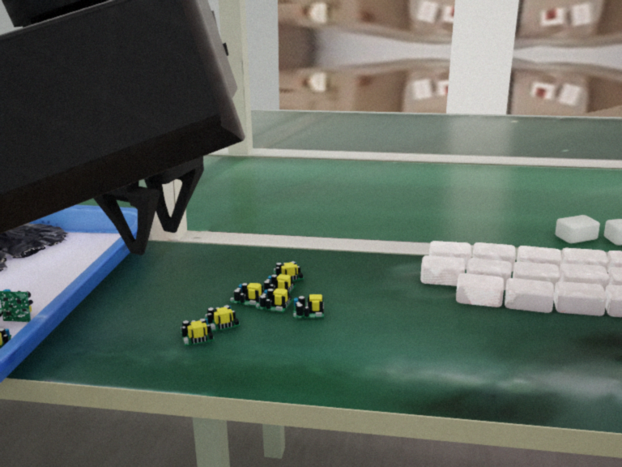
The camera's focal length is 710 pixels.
camera to the green circuit board @ (189, 337) distance pls
(Unit: cm)

76.8

Is the blue tray @ (14, 344) at less than 120 centimetres from the camera?

yes

Compute the depth difference, the point at (498, 247) minus the point at (19, 182). (Unit: cm)

59.9

Give me the range from the camera to the white housing @ (522, 291). (Unit: cm)

80.9

Is the camera more than 80 centimetres away from the point at (191, 107)?

no

Please report the distance between the lens and the point at (289, 222). (Unit: cm)

108.1

